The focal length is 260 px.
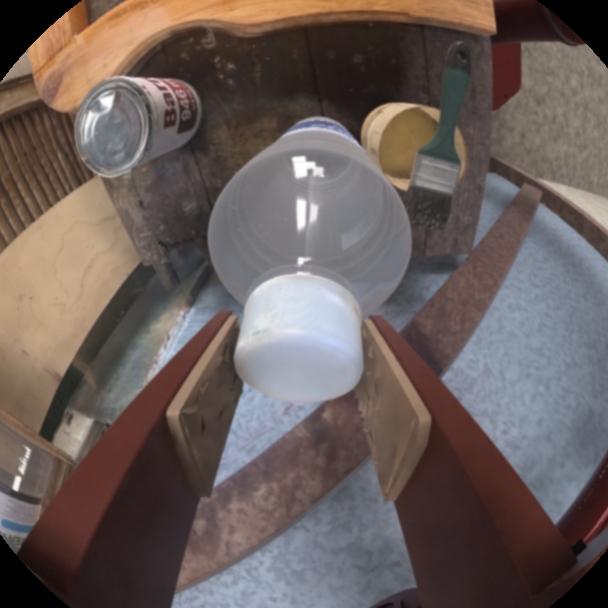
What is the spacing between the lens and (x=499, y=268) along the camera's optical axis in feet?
1.29

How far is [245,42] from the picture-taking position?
205mm

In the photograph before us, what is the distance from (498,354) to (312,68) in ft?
1.56

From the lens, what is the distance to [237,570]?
181mm

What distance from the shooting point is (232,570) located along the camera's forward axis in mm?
181

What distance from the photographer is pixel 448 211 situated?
235 millimetres

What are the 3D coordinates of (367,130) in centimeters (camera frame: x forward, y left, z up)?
(24.4, -7.0, 19.4)

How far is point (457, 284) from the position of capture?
385 mm

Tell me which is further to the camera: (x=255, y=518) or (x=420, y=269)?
(x=420, y=269)

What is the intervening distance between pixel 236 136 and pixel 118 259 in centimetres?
45.3

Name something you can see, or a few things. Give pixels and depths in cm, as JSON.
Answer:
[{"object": "varnish can", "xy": [170, 115], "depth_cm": 19.8}, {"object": "green handled paint brush", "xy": [429, 182], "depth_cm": 21.6}, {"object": "clear bottle", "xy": [331, 227], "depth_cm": 6.7}]

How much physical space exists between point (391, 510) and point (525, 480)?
0.18 meters

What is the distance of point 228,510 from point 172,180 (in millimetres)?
436

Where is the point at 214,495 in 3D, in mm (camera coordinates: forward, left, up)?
(223, 99, -207)

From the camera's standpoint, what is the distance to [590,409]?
0.667 feet

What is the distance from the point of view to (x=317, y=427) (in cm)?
26.8

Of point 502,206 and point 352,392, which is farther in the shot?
point 502,206

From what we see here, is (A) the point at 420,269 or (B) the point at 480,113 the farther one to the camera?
(A) the point at 420,269
